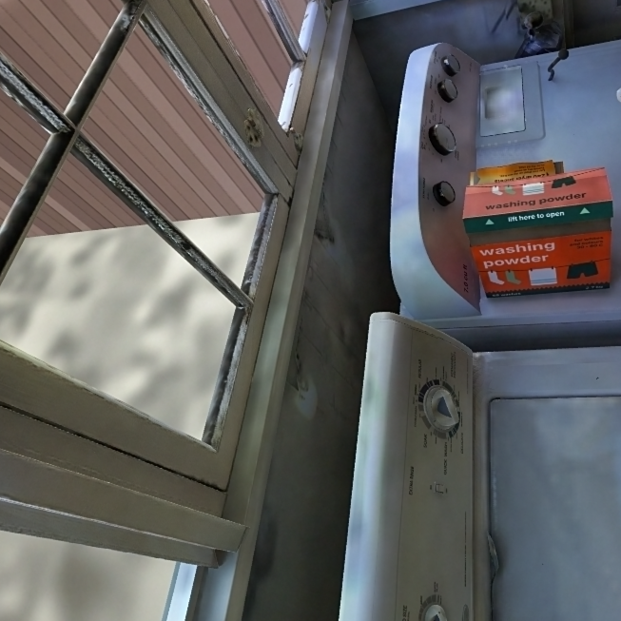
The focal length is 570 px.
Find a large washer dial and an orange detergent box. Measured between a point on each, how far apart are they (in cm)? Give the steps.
Large washer dial: pixel (437, 398), depth ≈ 89.0 cm
Orange detergent box: pixel (521, 226), depth ≈ 89.1 cm
Difference in the image plane ≈ 29.9 cm
Depth difference = 89.1 − 89.0 = 0.1 cm
Straight-line distance = √(difference in the image plane² + depth difference²) = √(29.9² + 0.1²) = 29.9 cm
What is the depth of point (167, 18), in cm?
81.7
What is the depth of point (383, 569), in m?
0.74
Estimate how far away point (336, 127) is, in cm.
138.6
